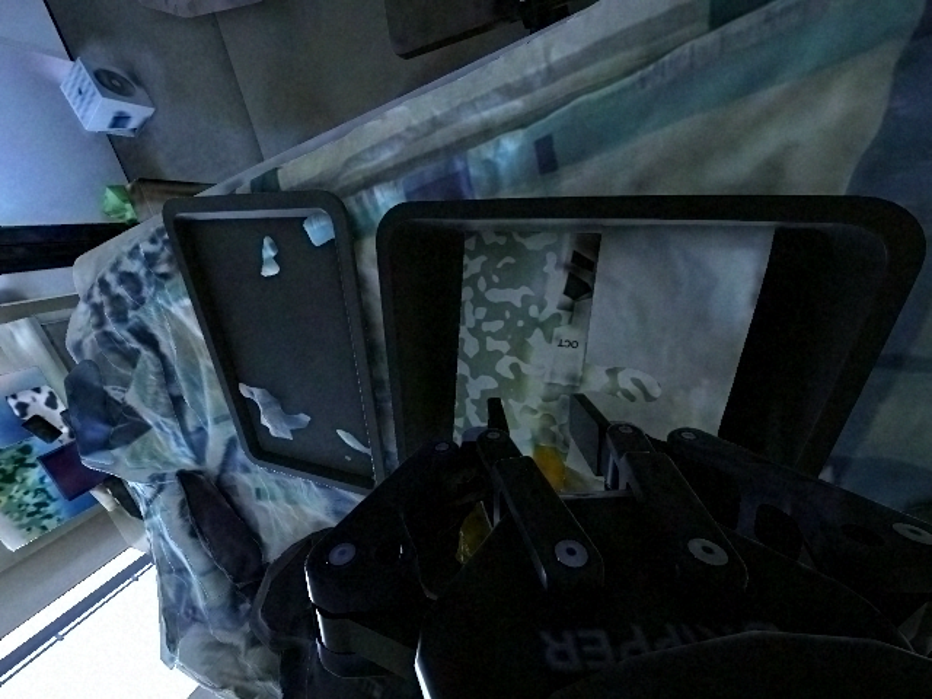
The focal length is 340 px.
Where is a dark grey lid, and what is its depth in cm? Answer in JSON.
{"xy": [309, 329], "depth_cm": 39.2}
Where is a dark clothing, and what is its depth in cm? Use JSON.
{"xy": [211, 510], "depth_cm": 57.9}
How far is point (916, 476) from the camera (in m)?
0.230
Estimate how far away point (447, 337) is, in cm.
30.1
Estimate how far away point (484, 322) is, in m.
0.253
